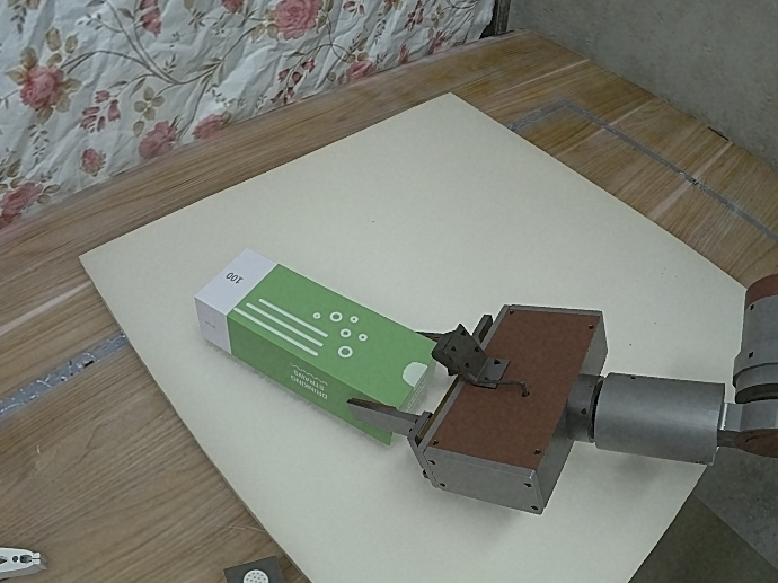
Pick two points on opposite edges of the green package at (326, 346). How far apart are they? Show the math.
Real span ≈ 20.9 cm
Endpoints: (209, 281), (420, 398)
Span in pixels = √((420 - 209)² + (398 - 281)²) = 241 px
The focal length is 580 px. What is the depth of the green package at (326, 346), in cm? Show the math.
Depth = focal length × real span / span in pixels = 580 × 20.9 / 241 = 50.3 cm
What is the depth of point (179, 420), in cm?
50.5
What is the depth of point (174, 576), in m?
0.403
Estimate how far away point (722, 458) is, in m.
1.211
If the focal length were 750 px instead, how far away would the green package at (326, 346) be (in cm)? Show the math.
Depth = focal length × real span / span in pixels = 750 × 20.9 / 241 = 65.0 cm
